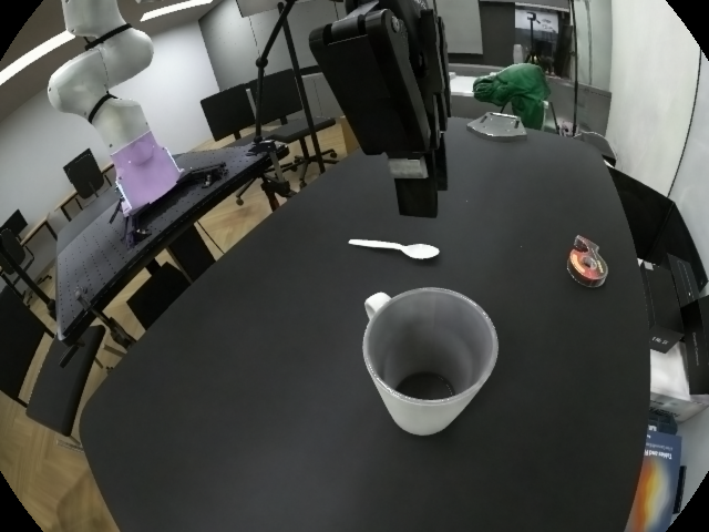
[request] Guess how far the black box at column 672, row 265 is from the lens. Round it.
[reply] approx. 39 cm
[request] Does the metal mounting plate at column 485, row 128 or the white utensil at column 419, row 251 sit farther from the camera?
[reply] the metal mounting plate
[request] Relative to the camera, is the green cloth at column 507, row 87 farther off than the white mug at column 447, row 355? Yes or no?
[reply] yes
